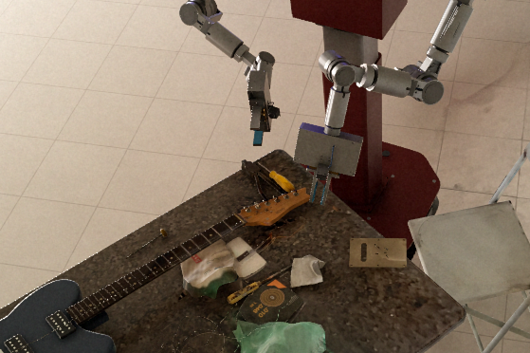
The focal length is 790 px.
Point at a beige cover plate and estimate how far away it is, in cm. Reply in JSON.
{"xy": [399, 252], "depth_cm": 192.5}
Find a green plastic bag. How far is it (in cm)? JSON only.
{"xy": [299, 340], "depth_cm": 171.7}
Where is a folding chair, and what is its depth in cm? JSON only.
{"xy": [503, 257], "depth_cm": 234.3}
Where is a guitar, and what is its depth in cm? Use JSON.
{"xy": [58, 327], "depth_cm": 169.5}
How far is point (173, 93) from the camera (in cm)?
347.4
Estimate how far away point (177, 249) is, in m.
1.853
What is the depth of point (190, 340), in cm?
178.6
